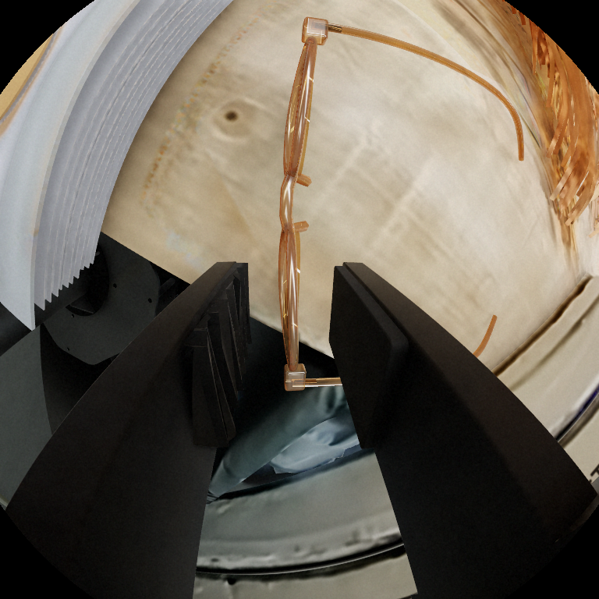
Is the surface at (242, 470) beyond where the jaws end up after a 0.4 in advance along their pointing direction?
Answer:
yes
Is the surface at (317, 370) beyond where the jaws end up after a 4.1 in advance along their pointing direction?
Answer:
no
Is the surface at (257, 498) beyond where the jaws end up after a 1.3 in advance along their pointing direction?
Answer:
no
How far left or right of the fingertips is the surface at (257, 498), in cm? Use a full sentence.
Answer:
The left-right offset of the surface at (257, 498) with respect to the end effector is 3.1 cm to the left.
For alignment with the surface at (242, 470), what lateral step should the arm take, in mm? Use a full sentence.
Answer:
With respect to the gripper tips, the lateral displacement of the surface at (242, 470) is 38 mm to the left.
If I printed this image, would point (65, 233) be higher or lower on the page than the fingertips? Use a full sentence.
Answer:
Point (65, 233) is higher in the image.
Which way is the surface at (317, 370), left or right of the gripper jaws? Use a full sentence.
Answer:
Compared with the jaws, the surface at (317, 370) is off to the right.
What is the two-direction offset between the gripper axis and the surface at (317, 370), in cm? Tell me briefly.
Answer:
Move 1.7 cm to the right and 6.5 cm down.
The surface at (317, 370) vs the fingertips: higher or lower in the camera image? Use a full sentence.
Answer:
In the camera image, the surface at (317, 370) appears lower than the fingertips.
